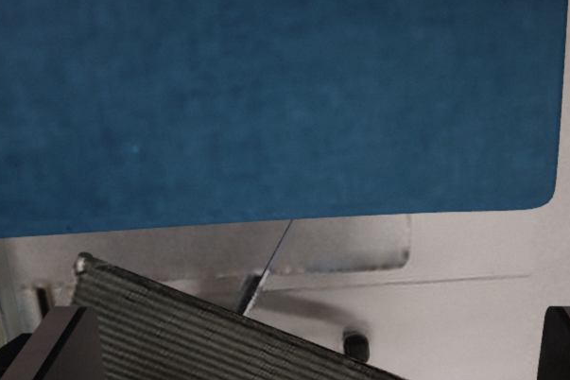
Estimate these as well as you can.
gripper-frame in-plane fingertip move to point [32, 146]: 184 mm left and 54 mm down.
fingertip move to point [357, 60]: 23 mm right, 2 mm up and 302 mm forward.
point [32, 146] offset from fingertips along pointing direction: 300 mm.
